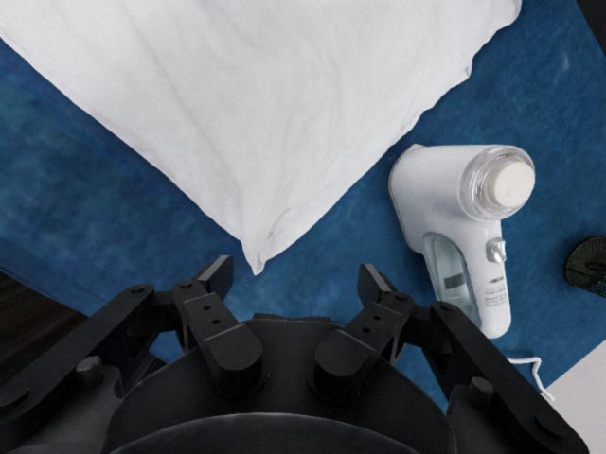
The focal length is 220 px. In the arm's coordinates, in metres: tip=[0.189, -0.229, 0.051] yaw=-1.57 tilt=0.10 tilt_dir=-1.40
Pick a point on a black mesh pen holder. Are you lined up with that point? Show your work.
Black mesh pen holder: pixel (589, 249)
Spot straight below the gripper: (290, 232)
Error right in the image ≈ 0.395 m
Error up in the image ≈ -0.005 m
Image right, in the arm's axes = (cos(yaw), sin(yaw)) = (cos(-1.57), sin(-1.57)) = (0.001, -1.000)
Image up, in the arm's axes = (-sin(yaw), cos(yaw)) = (1.000, 0.001)
Move = error right * image right + error up * image up = 0.395 * (0.001, -1.000) + (-0.005) * (1.000, 0.001) = (-0.005, -0.395) m
Target = tip + move = (0.189, -0.229) + (-0.005, -0.395) = (0.184, -0.624) m
Distance to move = sqrt((-0.005)^2 + (-0.395)^2) = 0.395 m
Lined up (within 0.02 m)? 0.395 >= 0.02, so no
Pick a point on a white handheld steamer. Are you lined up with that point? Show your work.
White handheld steamer: pixel (462, 221)
Spot straight below the gripper: (290, 232)
Error right in the image ≈ 0.142 m
Error up in the image ≈ 0.035 m
Image right, in the arm's axes = (cos(yaw), sin(yaw)) = (cos(-1.57), sin(-1.57)) = (0.001, -1.000)
Image up, in the arm's axes = (-sin(yaw), cos(yaw)) = (1.000, 0.001)
Move = error right * image right + error up * image up = 0.142 * (0.001, -1.000) + 0.035 * (1.000, 0.001) = (0.035, -0.142) m
Target = tip + move = (0.189, -0.229) + (0.035, -0.142) = (0.224, -0.371) m
Distance to move = sqrt(0.035^2 + (-0.142)^2) = 0.146 m
Lined up (within 0.02 m)? 0.146 >= 0.02, so no
